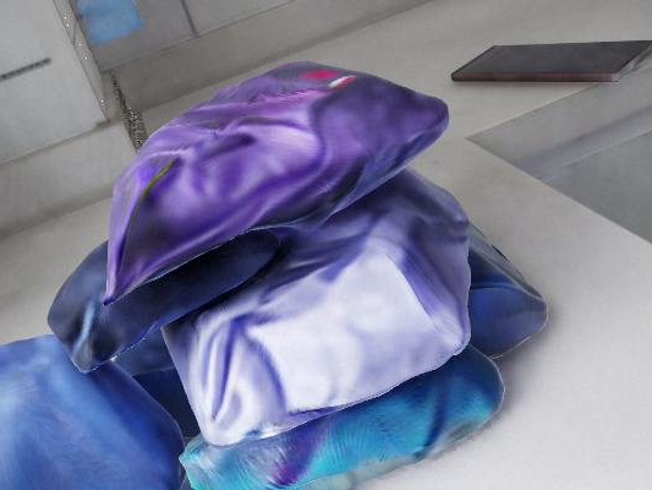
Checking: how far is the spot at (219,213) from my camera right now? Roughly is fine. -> 13 in
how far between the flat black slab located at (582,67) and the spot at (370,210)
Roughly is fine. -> 16 in
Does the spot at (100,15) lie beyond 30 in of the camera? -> no
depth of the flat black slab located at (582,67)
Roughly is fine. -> 27 in
